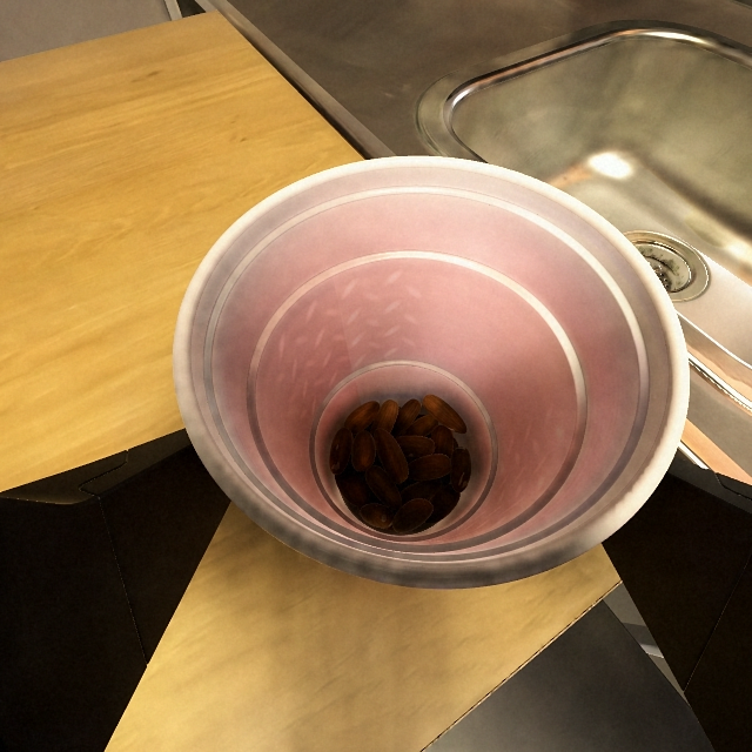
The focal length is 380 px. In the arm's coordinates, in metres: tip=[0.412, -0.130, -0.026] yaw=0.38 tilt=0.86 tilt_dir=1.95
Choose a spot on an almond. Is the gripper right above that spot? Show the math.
Almond: at (390, 456)
Going straight down, the gripper lands at: (398, 473)
Gap right in the picture ≈ -0.004 m
Gap up in the picture ≈ 0.007 m
Picture right, in the arm's axes = (cos(yaw), sin(yaw)) = (cos(0.38), sin(0.38)) = (0.929, 0.371)
Picture up, in the arm's axes = (-sin(yaw), cos(yaw)) = (-0.371, 0.929)
Move = gap right × picture right + gap up × picture up = -0.004 × (0.929, 0.371) + 0.007 × (-0.371, 0.929) = (-0.006, 0.005) m
New position = tip + move = (0.412, -0.130) + (-0.006, 0.005) = (0.406, -0.125) m
Distance to move = √((-0.006)² + 0.005²) = 0.008 m
Lined up (within 0.02 m)? 0.008 < 0.02, so yes
